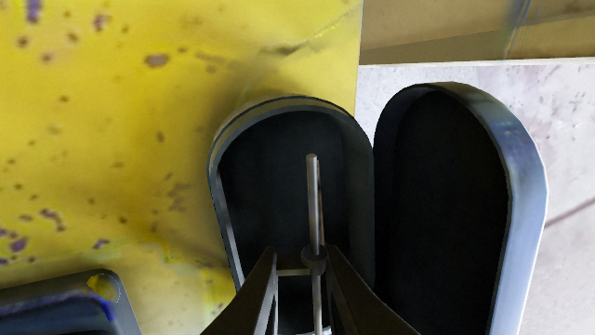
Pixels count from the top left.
[request] How far is the point at (516,254) from where the picture was taken?
(A) 12.3 cm (B) 3.1 cm (C) 24.3 cm (D) 6.2 cm
[reply] D
[request] What distance separates the small metal pin near (310,255) from the camera?
(A) 10.0 cm (B) 16.9 cm (C) 28.8 cm (D) 48.8 cm
[reply] A
[request] How distant is the point at (401,287) from the small metal pin near (310,255)?
(A) 15.0 cm (B) 2.8 cm (C) 8.6 cm (D) 4.9 cm
[reply] D
[request] What's the 3D distance the point at (390,316) to the point at (326,302)?
(A) 14.4 cm (B) 22.9 cm (C) 5.7 cm (D) 9.0 cm
[reply] D
[request] Work out how far the point at (465,123) is from the camera's viewpoint.
(A) 7.9 cm (B) 4.3 cm
[reply] A
[request] What distance is the point at (390,136) from the camera at?
(A) 11.3 cm (B) 20.3 cm
[reply] A
[request] Does the point at (401,287) or the point at (491,261) sit farther from the camera?
(A) the point at (491,261) (B) the point at (401,287)
[reply] B
